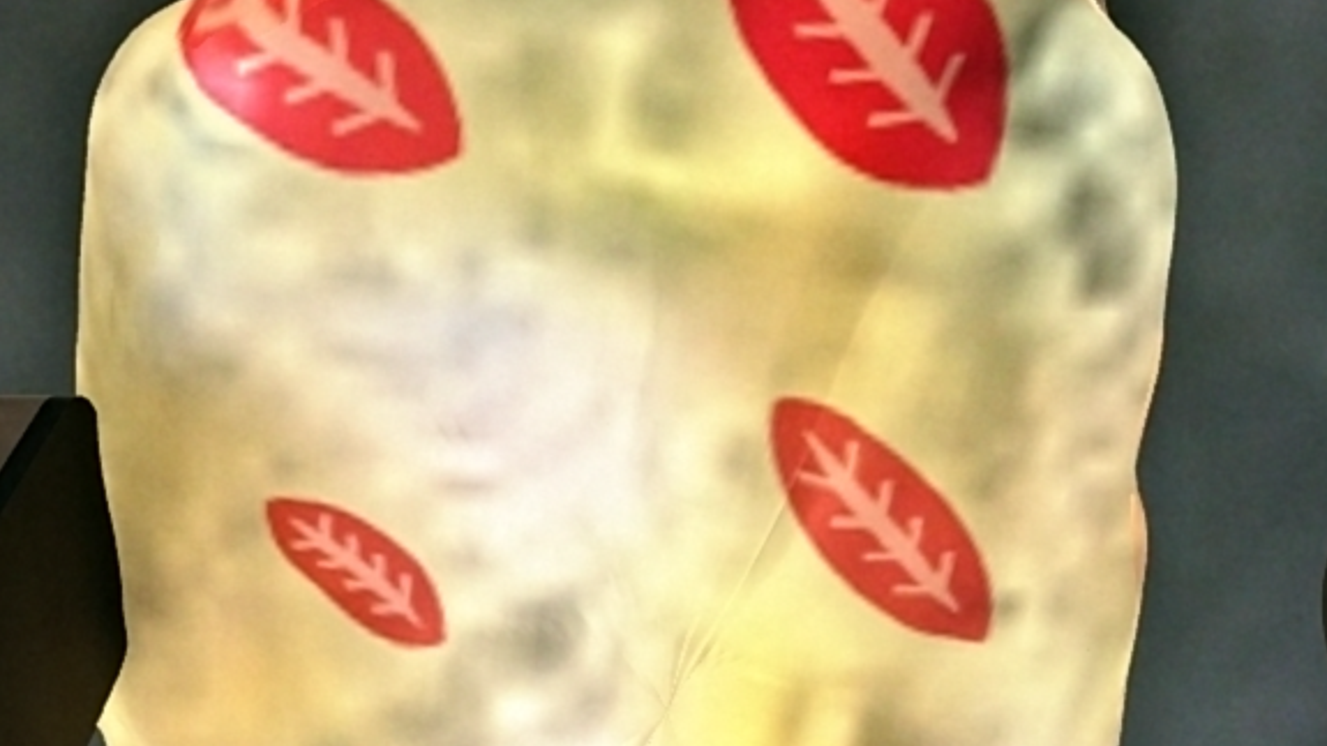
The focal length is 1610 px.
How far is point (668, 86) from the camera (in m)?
0.09
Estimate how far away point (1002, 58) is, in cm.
9.4
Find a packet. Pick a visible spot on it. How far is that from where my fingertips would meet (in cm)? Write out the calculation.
Where the fingertips would meet: at (726, 458), depth ≈ 11.7 cm
Packet: at (511, 557), depth ≈ 10.7 cm
Forward = object depth - fingertip depth = 10.7 - 11.7 = -1.0 cm
Right of the fingertips ≈ -1.5 cm
Down from the fingertips ≈ 0.5 cm
Distance = √(forward² + right² + down²) = √((-1.0)² + (-1.5)² + 0.5²) = 1.9 cm
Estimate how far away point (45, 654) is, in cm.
9.9
